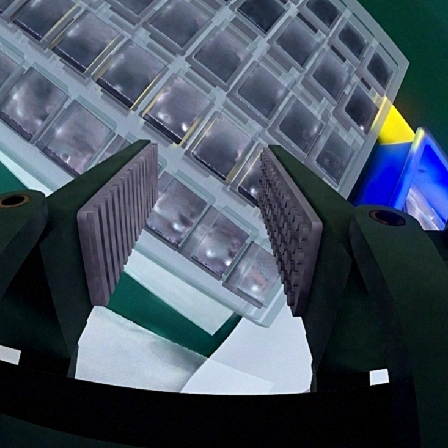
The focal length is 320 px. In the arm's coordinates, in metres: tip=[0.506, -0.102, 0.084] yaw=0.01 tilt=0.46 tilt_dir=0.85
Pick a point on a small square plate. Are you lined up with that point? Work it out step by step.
Small square plate: at (66, 145)
Going straight down, the gripper lands at: (189, 176)
Gap right in the picture ≈ -0.056 m
Gap up in the picture ≈ 0.012 m
Picture right, in the arm's axes = (cos(yaw), sin(yaw)) = (cos(0.01), sin(0.01)) = (1.000, 0.010)
Picture up, in the arm's axes = (-sin(yaw), cos(yaw)) = (-0.010, 1.000)
Move = gap right · picture right + gap up · picture up = -0.056 · (1.000, 0.010) + 0.012 · (-0.010, 1.000) = (-0.056, 0.011) m
New position = tip + move = (0.506, -0.102) + (-0.056, 0.011) = (0.450, -0.091) m
Distance to move = √((-0.056)² + 0.011²) = 0.057 m
Lined up (within 0.02 m)? 0.057 ≥ 0.02, so no
